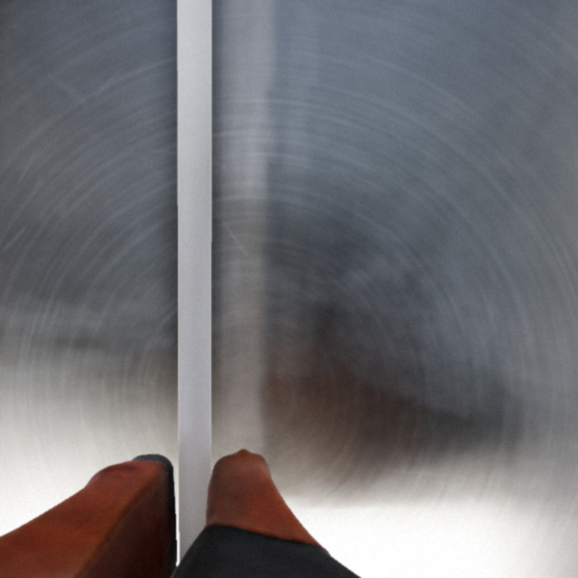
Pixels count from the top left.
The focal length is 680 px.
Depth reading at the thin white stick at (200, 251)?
About 10.1 cm
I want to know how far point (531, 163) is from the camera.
About 12.0 cm
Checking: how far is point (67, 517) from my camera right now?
About 7.7 cm
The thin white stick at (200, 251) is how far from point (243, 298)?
About 2.6 cm
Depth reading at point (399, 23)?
About 12.2 cm
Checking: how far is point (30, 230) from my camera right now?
About 12.9 cm
